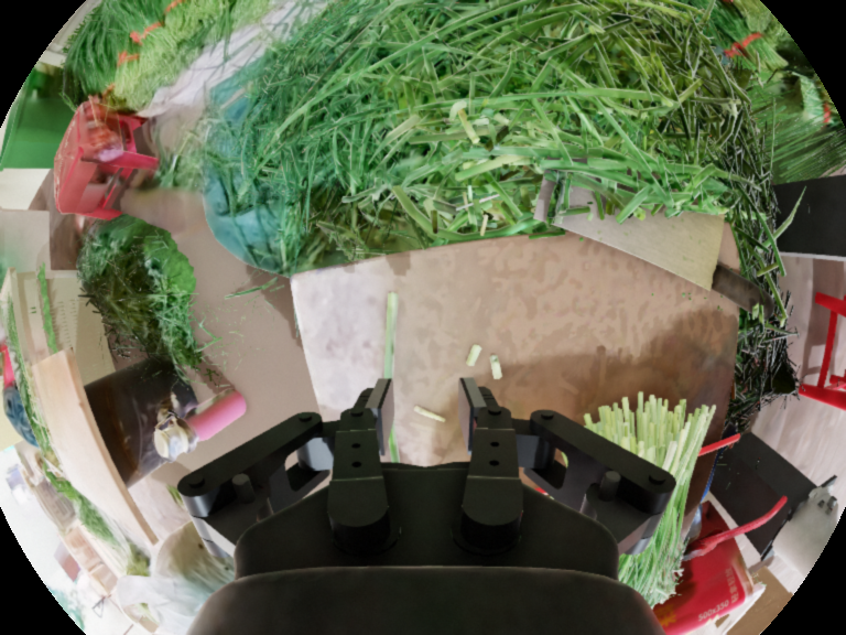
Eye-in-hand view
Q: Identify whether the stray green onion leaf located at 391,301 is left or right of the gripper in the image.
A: left
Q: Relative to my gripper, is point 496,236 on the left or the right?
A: right
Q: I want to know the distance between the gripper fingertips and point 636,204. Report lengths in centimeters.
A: 20.0
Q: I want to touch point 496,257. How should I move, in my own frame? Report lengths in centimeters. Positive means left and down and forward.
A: (-5.3, -7.1, 10.0)
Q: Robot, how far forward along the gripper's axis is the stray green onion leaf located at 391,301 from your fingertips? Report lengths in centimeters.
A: 10.8
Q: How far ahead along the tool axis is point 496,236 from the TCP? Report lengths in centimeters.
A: 10.4
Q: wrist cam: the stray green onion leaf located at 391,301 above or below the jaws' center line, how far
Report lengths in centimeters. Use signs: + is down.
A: -3.6
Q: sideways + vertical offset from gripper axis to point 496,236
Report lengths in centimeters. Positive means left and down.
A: (-5.4, -8.7)
